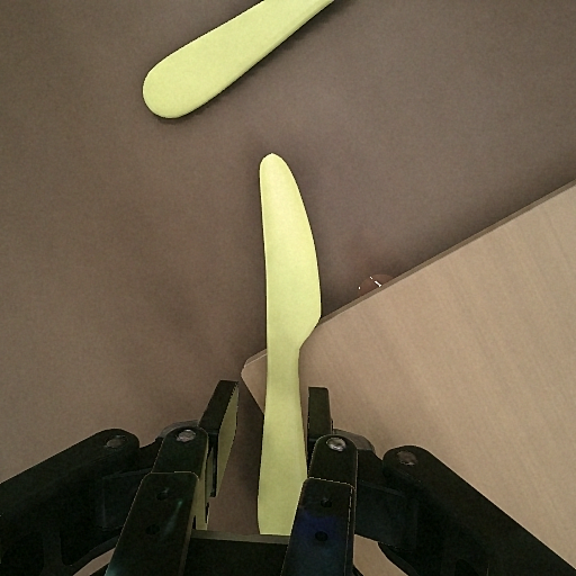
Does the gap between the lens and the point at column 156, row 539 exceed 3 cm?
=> yep
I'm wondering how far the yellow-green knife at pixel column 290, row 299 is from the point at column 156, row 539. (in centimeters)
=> 10.8
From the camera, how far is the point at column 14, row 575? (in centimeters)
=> 9.4
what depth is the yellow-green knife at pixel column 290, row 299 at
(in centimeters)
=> 17.4
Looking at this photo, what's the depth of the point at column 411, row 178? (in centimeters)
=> 18.1
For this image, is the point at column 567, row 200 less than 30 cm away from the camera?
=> yep
